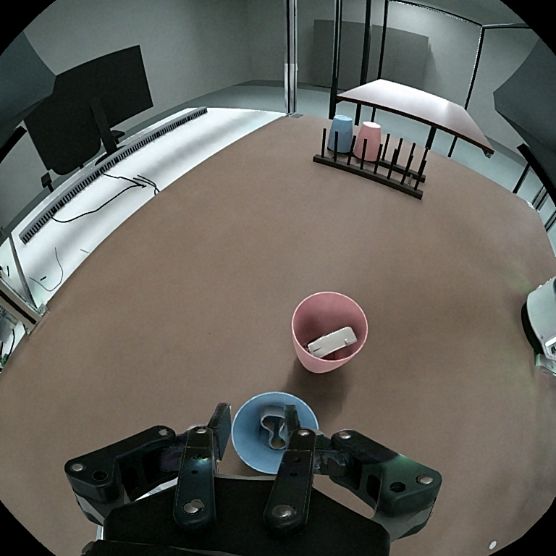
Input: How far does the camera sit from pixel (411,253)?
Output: 44.0 cm
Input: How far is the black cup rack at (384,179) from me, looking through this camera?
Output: 57.0 cm
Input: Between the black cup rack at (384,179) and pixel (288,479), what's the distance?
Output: 66.4 cm
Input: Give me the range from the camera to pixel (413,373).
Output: 30.5 cm
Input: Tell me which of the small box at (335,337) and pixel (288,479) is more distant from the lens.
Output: The small box at (335,337)
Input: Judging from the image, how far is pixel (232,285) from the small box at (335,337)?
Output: 21.0 cm
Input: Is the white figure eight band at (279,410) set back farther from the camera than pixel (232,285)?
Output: Nope
